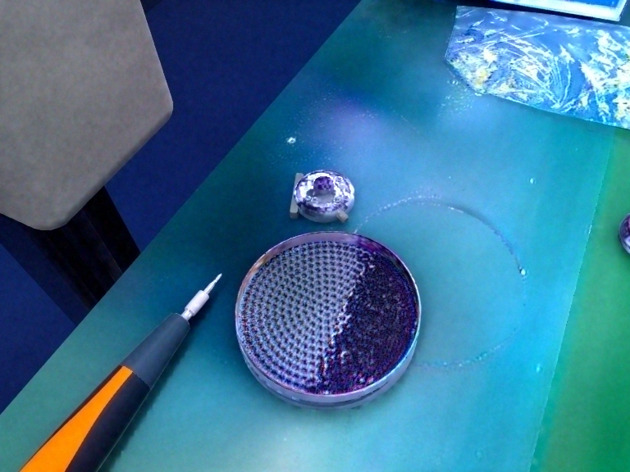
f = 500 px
For this image, is the camera closer to the crumpled plastic bag near (587, 83) or not, when compared with the round dish near (351, 290)?
a) Yes
b) No

b)

For this image, is the camera closer to the point at (575, 89) or not, when compared with the point at (328, 458)?
a) Yes
b) No

b)

For this image, is the camera closer to the point at (546, 369) or not, when compared with the point at (8, 319)?
a) No
b) Yes

b)

For this image, is the camera closer to the point at (474, 307) or not, when compared with the point at (305, 174)?
a) Yes
b) No

a)

Are the camera and the point at (376, 109) separated by more than 20 cm?
a) Yes
b) No

a)

